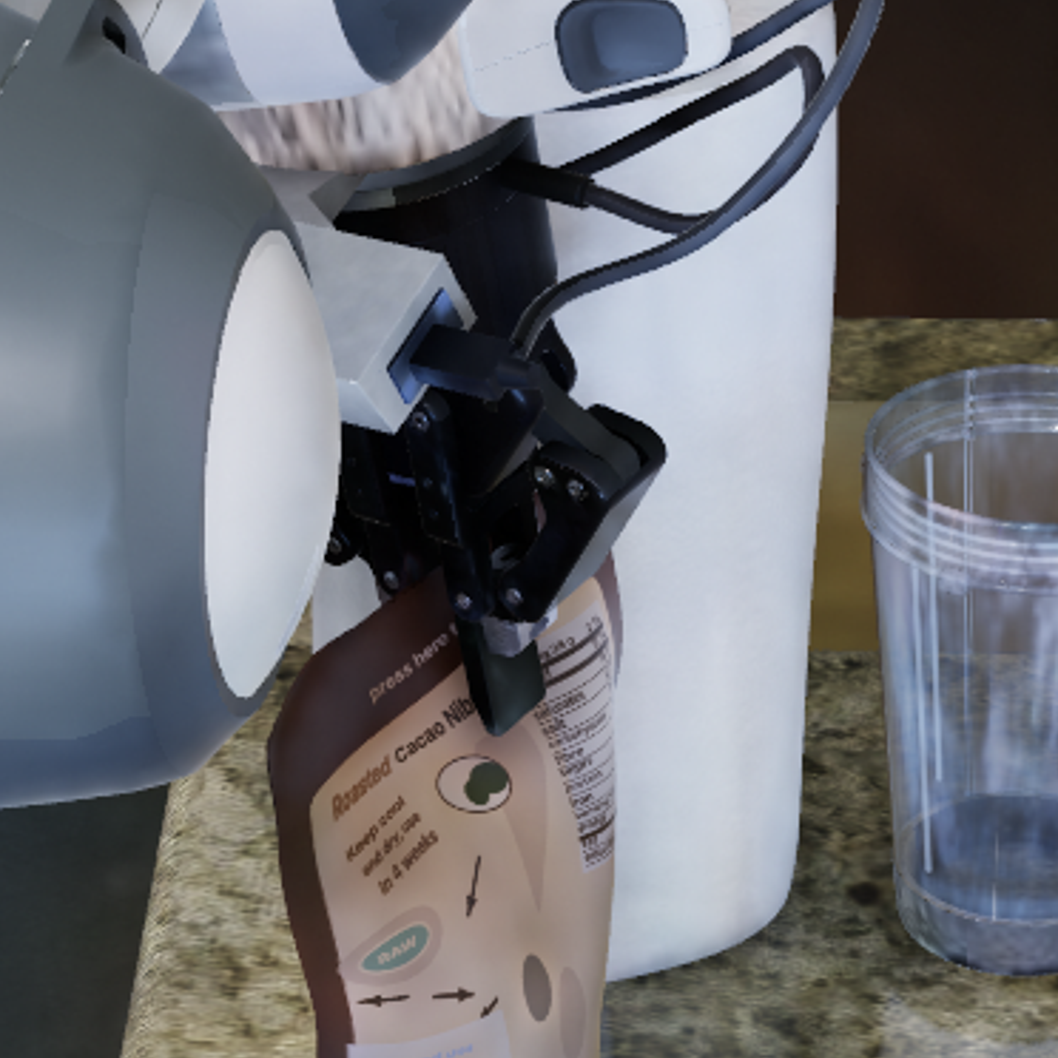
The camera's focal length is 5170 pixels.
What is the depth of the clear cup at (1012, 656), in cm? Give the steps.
Actual size ~ 17.8 cm
Edge pixels: (1012, 364), (1012, 975)
Apparent size = 975 - 364 = 611 px
Distance = focal length * actual size / apparent size = 5170 * 17.8 / 611 = 150.6 cm
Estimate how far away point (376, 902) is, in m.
1.32
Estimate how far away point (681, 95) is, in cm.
138.3
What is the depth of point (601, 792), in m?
1.37
